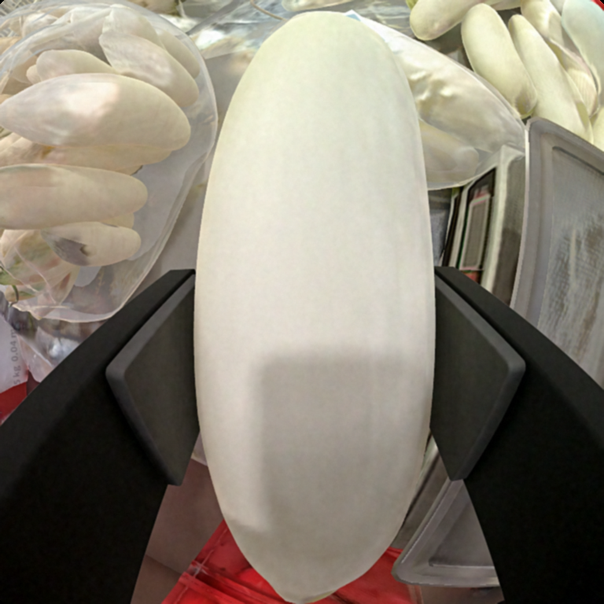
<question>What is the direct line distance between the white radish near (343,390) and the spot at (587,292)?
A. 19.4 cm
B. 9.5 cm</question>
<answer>A</answer>
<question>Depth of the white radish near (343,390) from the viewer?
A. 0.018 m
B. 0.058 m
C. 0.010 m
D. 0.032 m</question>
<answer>D</answer>
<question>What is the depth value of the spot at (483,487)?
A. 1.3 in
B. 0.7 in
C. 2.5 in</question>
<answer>A</answer>
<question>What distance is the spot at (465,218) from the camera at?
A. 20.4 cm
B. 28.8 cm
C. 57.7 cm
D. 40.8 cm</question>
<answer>A</answer>
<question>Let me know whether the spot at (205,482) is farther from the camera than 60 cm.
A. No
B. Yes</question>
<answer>B</answer>
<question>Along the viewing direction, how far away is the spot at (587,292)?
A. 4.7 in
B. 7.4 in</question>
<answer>A</answer>
